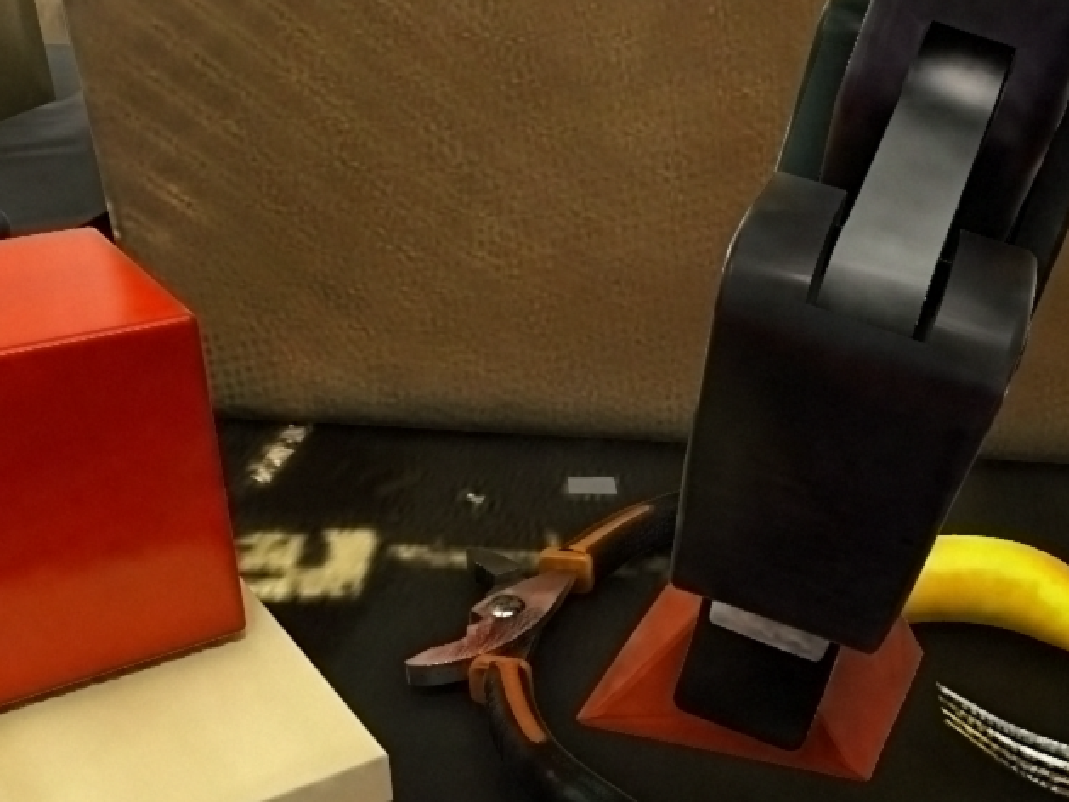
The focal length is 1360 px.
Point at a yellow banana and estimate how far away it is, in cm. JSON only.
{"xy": [1032, 609], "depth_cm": 42.8}
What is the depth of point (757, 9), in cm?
48.6
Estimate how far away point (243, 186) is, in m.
0.54
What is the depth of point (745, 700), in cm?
20.6
